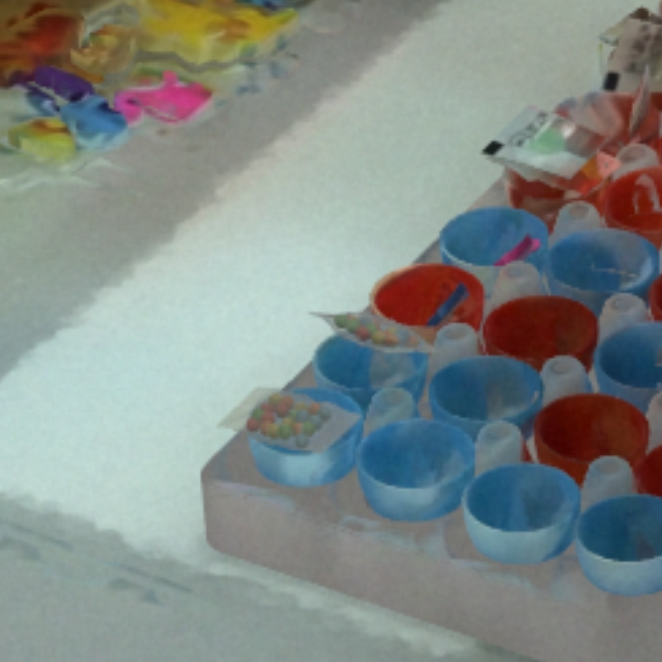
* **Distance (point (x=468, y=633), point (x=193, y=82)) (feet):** 1
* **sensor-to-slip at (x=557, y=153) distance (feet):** 5
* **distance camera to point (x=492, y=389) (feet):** 5
